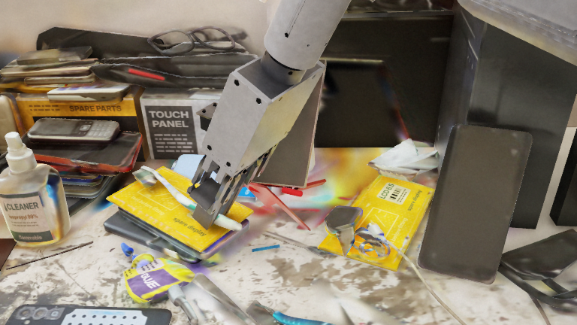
real length of the black phone at column 457, row 212, in millimetres?

160 millimeters

To pick up the black phone at column 457, row 212, how wide is it across, in millimetres?

80 millimeters

distance from camera to the keypad phone at column 87, row 133, in millimetres?

672 millimeters

